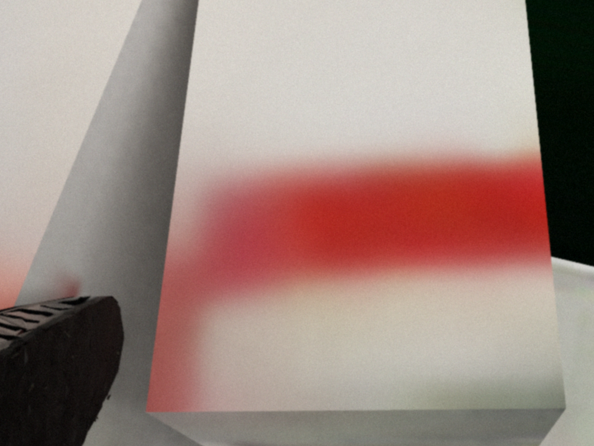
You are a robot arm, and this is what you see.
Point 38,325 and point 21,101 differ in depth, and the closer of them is point 38,325.
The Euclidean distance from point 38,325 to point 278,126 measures 53 millimetres.
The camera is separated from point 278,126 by 134 millimetres.
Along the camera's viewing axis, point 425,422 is 119 millimetres out.
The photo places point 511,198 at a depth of 121 millimetres.
